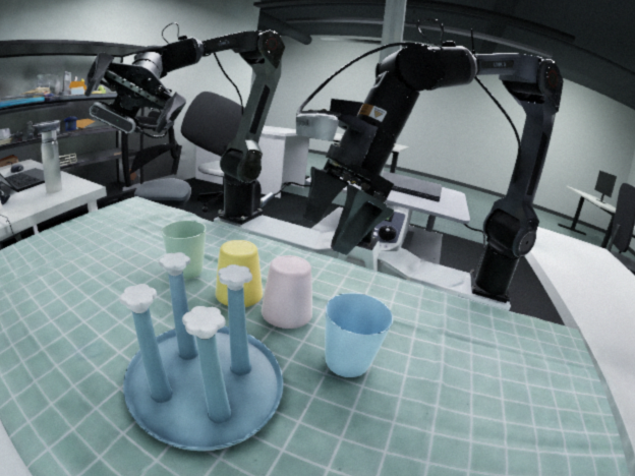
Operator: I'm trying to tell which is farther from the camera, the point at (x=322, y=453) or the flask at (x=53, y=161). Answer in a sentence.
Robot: That's the flask at (x=53, y=161).
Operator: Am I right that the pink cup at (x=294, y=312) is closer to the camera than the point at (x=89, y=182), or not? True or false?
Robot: True
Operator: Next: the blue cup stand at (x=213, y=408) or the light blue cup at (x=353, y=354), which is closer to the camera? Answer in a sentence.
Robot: It looks like the blue cup stand is nearer.
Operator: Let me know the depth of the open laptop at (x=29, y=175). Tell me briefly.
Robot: Roughly 96.4 cm from the viewpoint.
